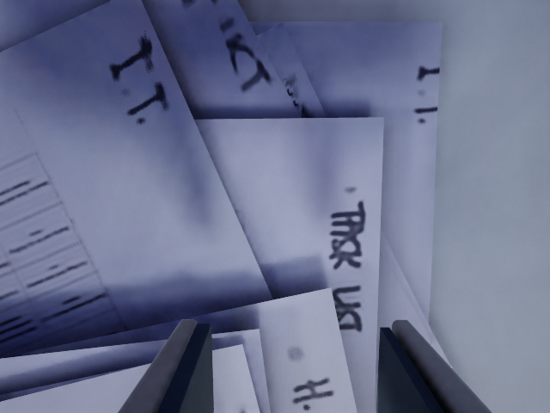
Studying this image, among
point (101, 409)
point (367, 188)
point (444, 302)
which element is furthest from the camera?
point (444, 302)

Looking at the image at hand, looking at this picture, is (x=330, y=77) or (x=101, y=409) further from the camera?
(x=330, y=77)

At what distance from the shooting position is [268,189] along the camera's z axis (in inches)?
5.15

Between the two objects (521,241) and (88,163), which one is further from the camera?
(521,241)

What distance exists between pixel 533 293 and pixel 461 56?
0.334 ft

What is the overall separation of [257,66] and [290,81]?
14mm

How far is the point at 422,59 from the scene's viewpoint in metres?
0.136

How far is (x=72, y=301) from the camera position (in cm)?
13.3

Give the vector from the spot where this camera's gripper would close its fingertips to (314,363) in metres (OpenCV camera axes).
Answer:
(0.009, 0.019, 0.045)

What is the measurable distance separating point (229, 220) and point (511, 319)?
0.416 feet

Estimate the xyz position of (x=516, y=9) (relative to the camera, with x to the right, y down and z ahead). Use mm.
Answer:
(90, -74, 135)

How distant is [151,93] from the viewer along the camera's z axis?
12.2 cm

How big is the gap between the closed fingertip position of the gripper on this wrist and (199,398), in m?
0.023

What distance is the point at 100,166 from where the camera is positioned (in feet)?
0.413

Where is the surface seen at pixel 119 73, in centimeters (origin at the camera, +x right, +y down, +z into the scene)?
(-5.2, -4.5, 12.1)

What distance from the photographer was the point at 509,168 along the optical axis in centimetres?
14.4

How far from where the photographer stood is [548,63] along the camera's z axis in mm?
138

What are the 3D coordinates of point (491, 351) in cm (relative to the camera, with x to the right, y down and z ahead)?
(9.3, 6.2, 15.5)

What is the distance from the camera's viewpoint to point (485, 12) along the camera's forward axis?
0.443 ft

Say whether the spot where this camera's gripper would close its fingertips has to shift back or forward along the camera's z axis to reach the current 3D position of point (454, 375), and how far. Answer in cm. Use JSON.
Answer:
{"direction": "back", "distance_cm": 2.1}

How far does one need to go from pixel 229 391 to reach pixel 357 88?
0.115 metres

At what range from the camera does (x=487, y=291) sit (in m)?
0.151

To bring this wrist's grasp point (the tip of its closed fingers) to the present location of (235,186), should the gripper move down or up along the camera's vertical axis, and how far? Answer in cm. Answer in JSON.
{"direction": "up", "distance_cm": 4.3}

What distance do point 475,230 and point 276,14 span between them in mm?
116

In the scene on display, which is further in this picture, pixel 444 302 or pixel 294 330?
pixel 444 302

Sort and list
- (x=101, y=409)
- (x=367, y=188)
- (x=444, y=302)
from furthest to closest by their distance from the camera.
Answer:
1. (x=444, y=302)
2. (x=367, y=188)
3. (x=101, y=409)

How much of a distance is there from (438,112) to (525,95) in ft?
0.110
